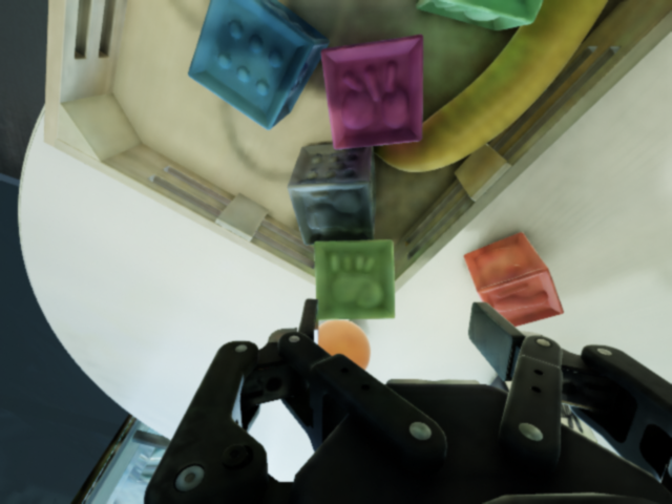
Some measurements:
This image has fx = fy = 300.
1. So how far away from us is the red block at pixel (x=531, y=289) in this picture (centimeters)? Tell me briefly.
24.8 centimeters or so.
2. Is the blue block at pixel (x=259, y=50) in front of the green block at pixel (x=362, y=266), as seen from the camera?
Yes
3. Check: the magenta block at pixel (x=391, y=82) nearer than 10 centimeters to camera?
No
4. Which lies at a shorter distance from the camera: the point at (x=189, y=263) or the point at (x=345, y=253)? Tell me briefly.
the point at (x=345, y=253)
